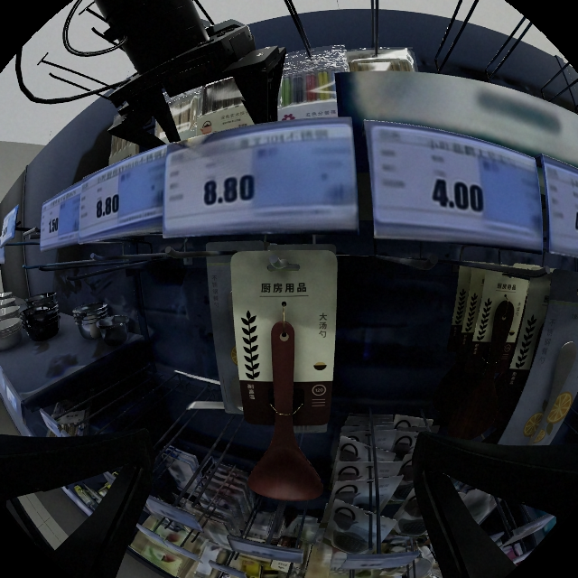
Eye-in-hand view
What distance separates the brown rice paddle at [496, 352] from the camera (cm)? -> It's about 22.5cm away.
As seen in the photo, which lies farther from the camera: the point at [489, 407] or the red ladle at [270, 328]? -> Probably the point at [489, 407].
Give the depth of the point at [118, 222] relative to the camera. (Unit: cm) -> I'd say 10.7cm.
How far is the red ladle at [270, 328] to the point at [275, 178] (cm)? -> It comes to 10.8cm.
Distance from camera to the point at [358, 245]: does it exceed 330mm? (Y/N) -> Y
